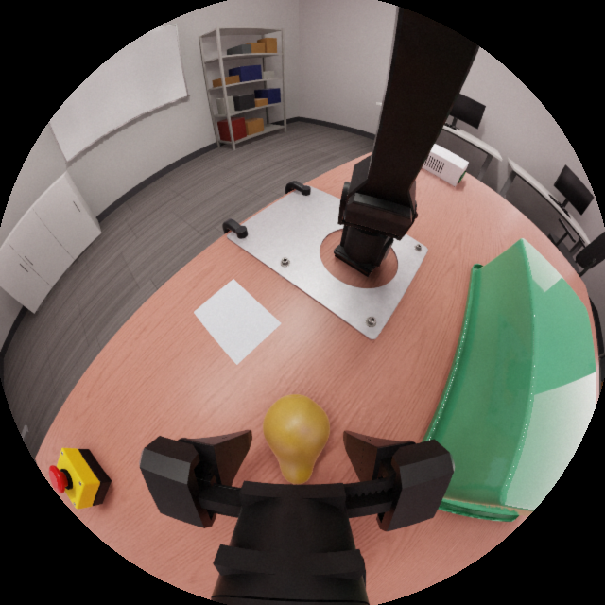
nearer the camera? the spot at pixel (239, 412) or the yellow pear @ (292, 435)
The yellow pear @ (292, 435)

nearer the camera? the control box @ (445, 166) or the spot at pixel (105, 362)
The spot at pixel (105, 362)

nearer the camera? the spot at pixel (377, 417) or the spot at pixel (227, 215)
The spot at pixel (377, 417)

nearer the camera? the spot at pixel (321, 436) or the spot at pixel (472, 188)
The spot at pixel (321, 436)

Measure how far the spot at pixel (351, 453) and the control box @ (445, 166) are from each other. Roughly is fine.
29 in

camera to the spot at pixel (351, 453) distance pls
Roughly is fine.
6 in

